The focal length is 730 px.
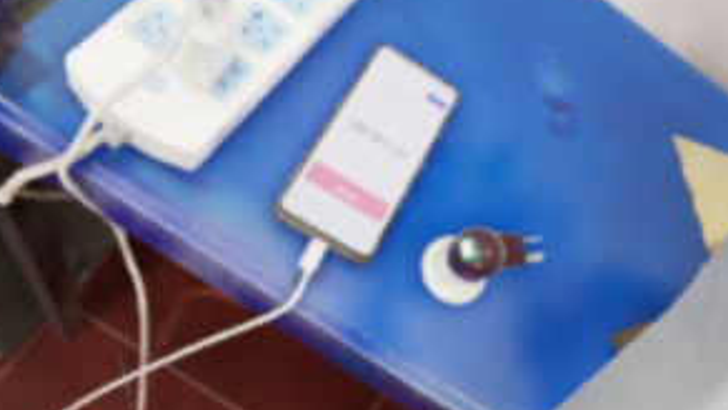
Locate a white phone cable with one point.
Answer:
[306, 258]

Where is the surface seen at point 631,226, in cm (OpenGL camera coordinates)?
(21.8, -1.7, -56.7)

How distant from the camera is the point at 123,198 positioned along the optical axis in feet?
1.53

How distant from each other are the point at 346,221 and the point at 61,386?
82.0 cm

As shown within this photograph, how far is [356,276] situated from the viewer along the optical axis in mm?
491

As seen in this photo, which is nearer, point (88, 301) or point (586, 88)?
point (586, 88)

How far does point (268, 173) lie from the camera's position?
19.64 inches

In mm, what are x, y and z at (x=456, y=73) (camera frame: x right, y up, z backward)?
(75, 104, -571)

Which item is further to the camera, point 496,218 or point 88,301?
point 88,301

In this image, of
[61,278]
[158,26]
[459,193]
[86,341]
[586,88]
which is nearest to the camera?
[158,26]

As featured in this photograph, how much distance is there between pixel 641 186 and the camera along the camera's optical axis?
58.4 cm

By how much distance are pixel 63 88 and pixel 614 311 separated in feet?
1.34

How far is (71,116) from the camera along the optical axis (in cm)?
47.9

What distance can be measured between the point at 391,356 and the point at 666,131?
0.33 m

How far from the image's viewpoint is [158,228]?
0.47 m

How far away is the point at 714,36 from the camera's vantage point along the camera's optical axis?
619 mm

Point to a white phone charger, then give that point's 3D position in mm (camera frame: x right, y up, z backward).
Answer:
[211, 23], at (-83, 102, -420)

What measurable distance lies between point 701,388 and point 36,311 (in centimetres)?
107.7

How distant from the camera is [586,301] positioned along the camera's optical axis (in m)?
0.53
